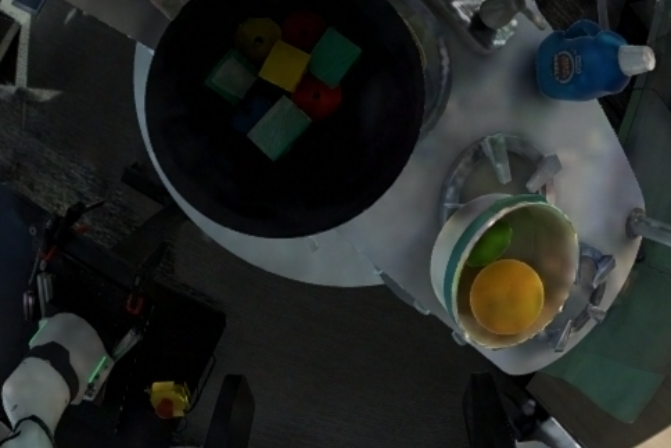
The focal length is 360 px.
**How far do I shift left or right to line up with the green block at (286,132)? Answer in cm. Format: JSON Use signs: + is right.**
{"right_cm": -4.6}

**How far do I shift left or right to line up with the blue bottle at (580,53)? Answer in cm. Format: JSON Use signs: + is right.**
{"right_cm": 18.8}

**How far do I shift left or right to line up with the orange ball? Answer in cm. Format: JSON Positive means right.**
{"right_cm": 12.5}

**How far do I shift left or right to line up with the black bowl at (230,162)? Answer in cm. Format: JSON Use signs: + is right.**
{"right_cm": -9.2}

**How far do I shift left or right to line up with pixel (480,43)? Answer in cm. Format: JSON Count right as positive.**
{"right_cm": 10.7}

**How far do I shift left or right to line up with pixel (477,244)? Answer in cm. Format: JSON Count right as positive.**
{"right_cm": 9.4}

